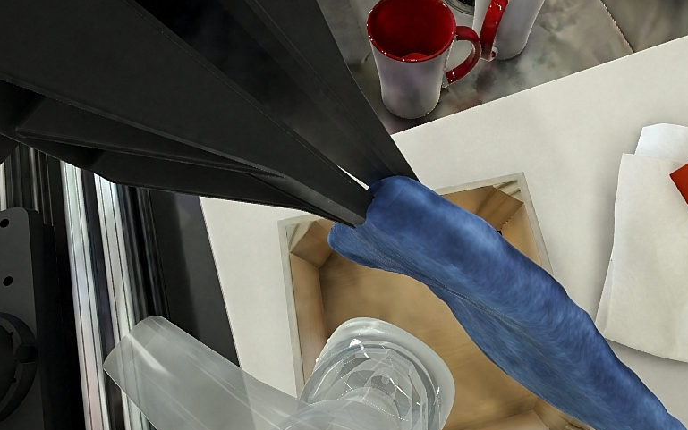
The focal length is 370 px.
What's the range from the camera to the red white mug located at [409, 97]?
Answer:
~16.3 inches
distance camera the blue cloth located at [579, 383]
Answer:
~3.6 inches
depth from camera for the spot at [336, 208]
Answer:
~3.5 inches
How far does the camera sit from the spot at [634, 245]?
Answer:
~7.4 inches
